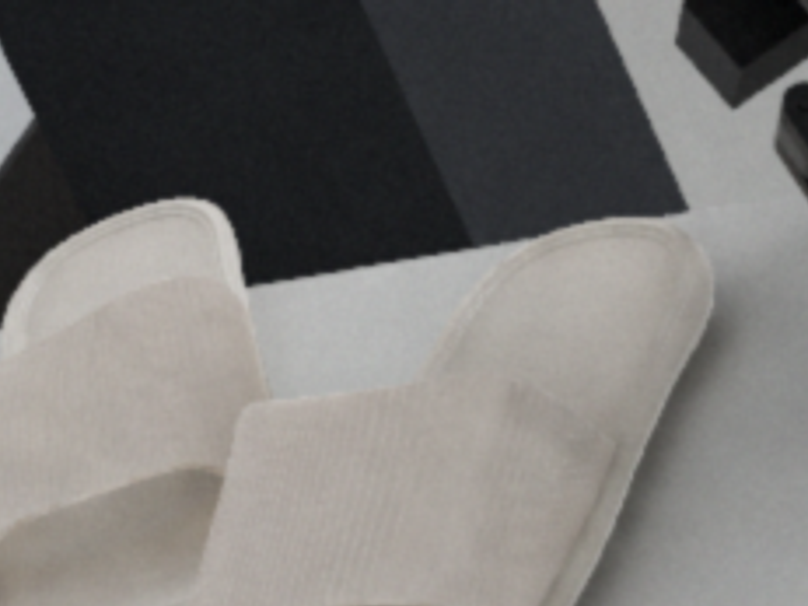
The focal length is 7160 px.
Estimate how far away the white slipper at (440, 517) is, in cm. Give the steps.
Real span ≈ 10.5 cm
Edges: (238, 424), (584, 584)
Span in the image = √((584 - 238)² + (584 - 424)²) = 381 px
Depth = focal length · real span / span in the image = 7160 · 10.5 / 381 = 197.3 cm
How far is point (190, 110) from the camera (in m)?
2.430
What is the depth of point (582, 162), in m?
2.494
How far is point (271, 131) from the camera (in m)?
2.423
